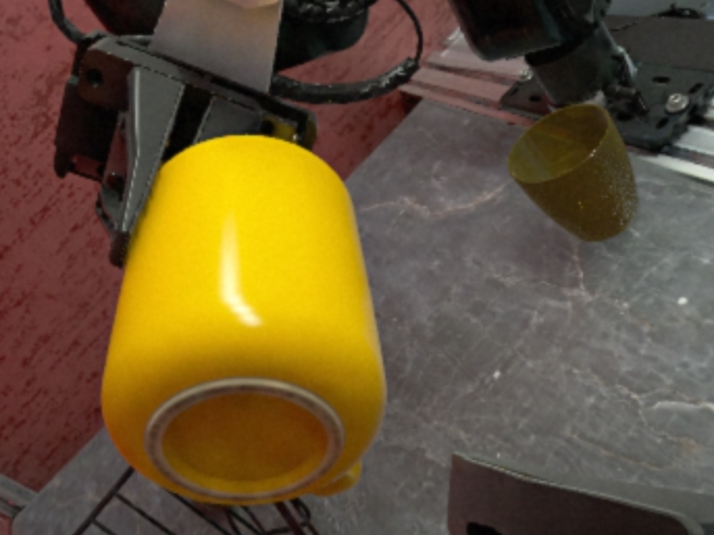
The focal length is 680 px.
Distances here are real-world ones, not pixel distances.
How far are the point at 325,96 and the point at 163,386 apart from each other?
0.221 m

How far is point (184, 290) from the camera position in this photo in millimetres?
170

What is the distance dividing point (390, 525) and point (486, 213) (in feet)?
0.924

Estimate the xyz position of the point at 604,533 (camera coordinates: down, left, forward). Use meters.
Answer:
(0.027, -0.024, 0.070)

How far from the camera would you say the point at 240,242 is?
0.597ft

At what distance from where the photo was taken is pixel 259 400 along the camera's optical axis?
0.171 m

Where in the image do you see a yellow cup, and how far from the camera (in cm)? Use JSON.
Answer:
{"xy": [269, 311], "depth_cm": 16.5}

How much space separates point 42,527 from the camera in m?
0.744

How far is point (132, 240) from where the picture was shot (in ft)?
0.711

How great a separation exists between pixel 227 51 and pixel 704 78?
404 mm

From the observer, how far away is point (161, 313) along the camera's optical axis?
0.167 meters

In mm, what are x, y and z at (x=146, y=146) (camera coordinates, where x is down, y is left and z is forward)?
(-42, 74, 228)

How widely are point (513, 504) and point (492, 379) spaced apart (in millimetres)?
403

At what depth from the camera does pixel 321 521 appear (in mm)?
500

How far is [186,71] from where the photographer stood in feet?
0.871

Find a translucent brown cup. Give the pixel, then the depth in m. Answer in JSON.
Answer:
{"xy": [581, 169], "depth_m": 0.453}

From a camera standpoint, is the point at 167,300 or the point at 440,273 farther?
the point at 440,273
